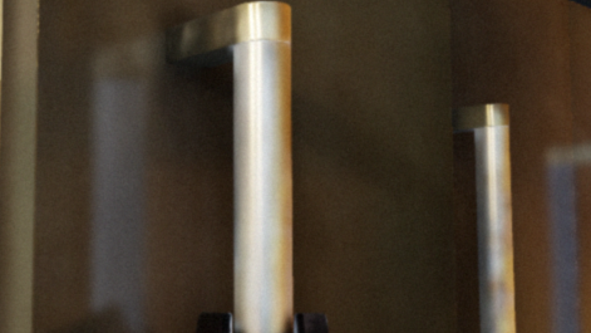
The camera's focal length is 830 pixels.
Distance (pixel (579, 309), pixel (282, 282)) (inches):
11.3
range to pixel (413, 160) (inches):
10.6
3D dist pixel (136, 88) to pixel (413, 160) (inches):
4.2
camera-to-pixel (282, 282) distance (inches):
6.9
